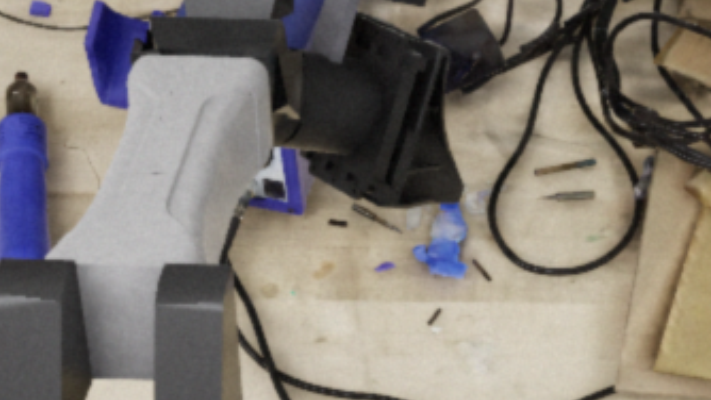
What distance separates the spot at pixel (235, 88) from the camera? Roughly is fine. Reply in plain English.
Estimated at 75 centimeters.

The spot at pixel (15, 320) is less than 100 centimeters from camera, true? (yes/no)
yes

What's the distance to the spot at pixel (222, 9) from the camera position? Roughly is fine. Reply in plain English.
I'd estimate 85 centimeters.

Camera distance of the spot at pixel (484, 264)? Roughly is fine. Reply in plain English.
Depth: 113 centimeters.

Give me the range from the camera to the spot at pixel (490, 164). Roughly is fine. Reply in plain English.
118 centimeters, roughly.

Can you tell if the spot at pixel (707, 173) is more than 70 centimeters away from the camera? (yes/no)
yes

